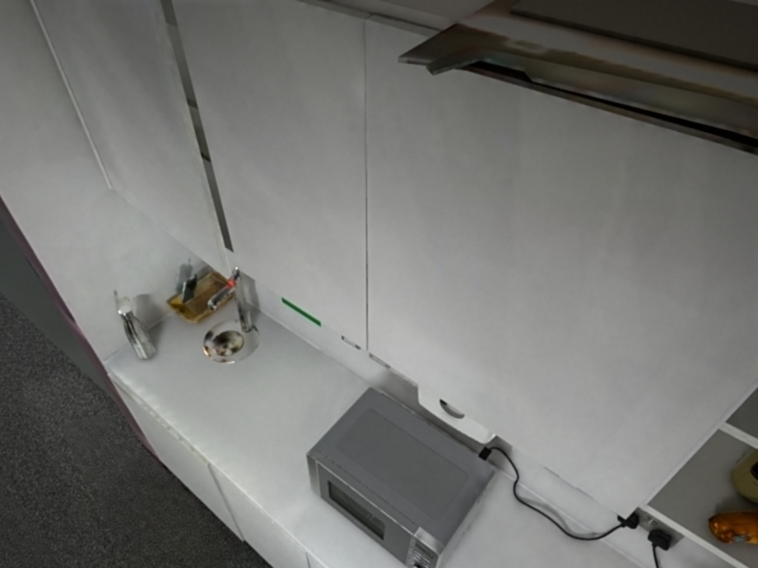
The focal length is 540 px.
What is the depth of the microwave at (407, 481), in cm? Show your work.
Physical span ≈ 45.1 cm
Edge pixels: (330, 429), (469, 523)
Span in pixels = sqrt((469 - 330)^2 + (523 - 429)^2) = 168 px
Depth = focal length * physical span / span in pixels = 540 * 45.1 / 168 = 145.0 cm
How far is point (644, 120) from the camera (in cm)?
49.0
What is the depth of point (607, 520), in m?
1.508
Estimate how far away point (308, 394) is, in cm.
194.9
